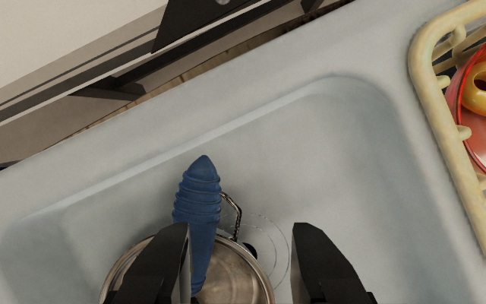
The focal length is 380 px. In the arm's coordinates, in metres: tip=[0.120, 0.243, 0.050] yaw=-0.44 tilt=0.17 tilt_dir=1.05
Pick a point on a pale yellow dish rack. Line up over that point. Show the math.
Pale yellow dish rack: at (471, 180)
Going straight down, the gripper lands at: (241, 210)
Error right in the image ≈ 0.103 m
Error up in the image ≈ 0.024 m
Image right, in the arm's axes = (cos(yaw), sin(yaw)) = (cos(-0.44), sin(-0.44)) = (0.905, -0.426)
Image up, in the arm's axes = (-sin(yaw), cos(yaw)) = (0.426, 0.905)
Move = error right × image right + error up × image up = 0.103 × (0.905, -0.426) + 0.024 × (0.426, 0.905) = (0.103, -0.022) m
New position = tip + move = (0.120, 0.243) + (0.103, -0.022) = (0.223, 0.221) m
Distance to move = √(0.103² + (-0.022)²) = 0.105 m
Lined up before moving (within 0.02 m)? 0.105 ≥ 0.02, so no
